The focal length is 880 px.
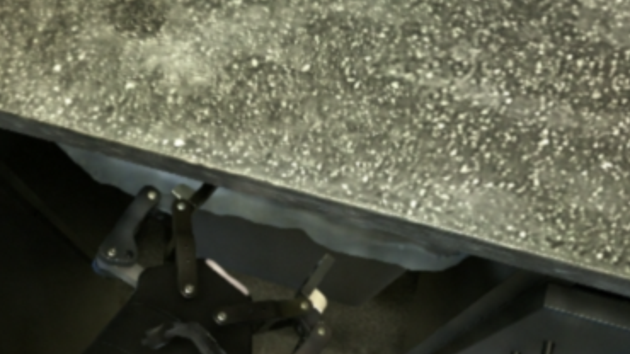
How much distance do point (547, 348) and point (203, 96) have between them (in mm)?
404

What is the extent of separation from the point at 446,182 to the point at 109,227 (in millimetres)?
766

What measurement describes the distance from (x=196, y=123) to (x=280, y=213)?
261 millimetres

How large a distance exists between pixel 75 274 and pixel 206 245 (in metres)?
0.19

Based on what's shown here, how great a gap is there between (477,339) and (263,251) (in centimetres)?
30.8

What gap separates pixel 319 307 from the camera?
0.56 metres

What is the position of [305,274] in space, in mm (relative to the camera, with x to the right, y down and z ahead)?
(-12, 125, 1131)

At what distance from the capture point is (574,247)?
44.7cm

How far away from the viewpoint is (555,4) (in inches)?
19.14

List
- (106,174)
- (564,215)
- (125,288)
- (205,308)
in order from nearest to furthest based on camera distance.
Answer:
(564,215) → (205,308) → (106,174) → (125,288)

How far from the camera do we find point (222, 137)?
18.06 inches

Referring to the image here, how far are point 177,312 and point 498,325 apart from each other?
334 millimetres

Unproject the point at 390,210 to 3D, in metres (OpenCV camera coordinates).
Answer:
(0.038, 0.017, 0.450)

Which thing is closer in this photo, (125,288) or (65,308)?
(65,308)

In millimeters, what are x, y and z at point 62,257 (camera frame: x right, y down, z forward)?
(-275, 88, 949)

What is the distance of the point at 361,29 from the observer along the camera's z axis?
479 millimetres

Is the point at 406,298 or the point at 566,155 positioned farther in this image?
the point at 406,298

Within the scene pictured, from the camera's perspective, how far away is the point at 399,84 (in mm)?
470

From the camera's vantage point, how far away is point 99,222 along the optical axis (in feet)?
3.57

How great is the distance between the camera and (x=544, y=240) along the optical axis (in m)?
0.45

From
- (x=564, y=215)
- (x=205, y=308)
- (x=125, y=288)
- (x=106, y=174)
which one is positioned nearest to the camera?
(x=564, y=215)

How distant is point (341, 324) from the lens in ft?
4.24

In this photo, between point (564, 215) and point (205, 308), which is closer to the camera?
point (564, 215)
